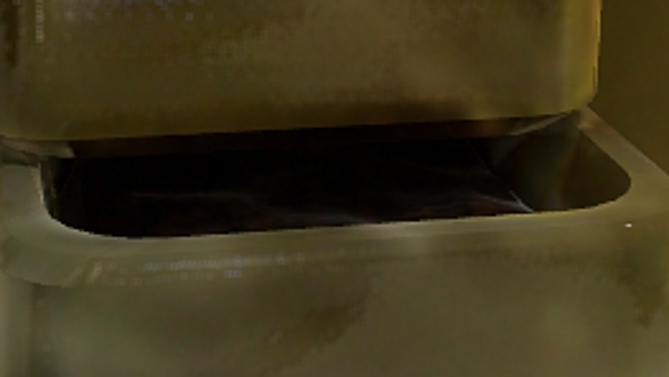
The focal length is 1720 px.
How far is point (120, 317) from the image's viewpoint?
0.203 m

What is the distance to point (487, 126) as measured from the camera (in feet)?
0.801

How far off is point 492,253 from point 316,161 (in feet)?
0.207

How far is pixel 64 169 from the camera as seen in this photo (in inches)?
10.99

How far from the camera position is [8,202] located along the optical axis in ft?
0.724

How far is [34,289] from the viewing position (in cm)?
20.4

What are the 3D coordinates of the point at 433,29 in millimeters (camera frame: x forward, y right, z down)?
(236, 14, -22)

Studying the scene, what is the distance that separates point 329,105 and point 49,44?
39 mm

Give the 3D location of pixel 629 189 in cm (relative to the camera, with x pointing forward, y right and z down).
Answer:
(22.6, 3.9, 0.0)

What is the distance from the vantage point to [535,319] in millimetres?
215

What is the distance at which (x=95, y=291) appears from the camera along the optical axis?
20.2 cm

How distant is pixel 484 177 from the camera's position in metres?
0.265

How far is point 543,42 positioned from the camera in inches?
9.45

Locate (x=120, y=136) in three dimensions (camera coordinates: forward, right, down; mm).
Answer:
(233, -29, -7)
